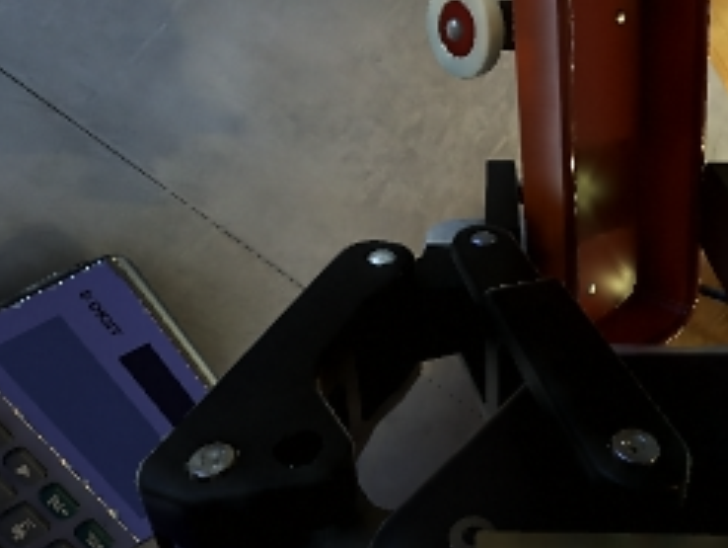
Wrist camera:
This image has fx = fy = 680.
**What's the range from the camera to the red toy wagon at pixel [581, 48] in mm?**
139 millimetres

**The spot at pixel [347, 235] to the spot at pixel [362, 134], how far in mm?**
41 millimetres

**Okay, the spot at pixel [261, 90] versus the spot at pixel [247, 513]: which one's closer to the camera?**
the spot at pixel [247, 513]

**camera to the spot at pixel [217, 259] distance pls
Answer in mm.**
268 millimetres

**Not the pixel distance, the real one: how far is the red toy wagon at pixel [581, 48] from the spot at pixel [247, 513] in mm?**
111 millimetres

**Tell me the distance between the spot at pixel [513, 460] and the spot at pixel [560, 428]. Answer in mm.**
7 millimetres

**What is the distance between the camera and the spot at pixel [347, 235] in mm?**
283 millimetres

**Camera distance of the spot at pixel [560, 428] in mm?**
79 millimetres

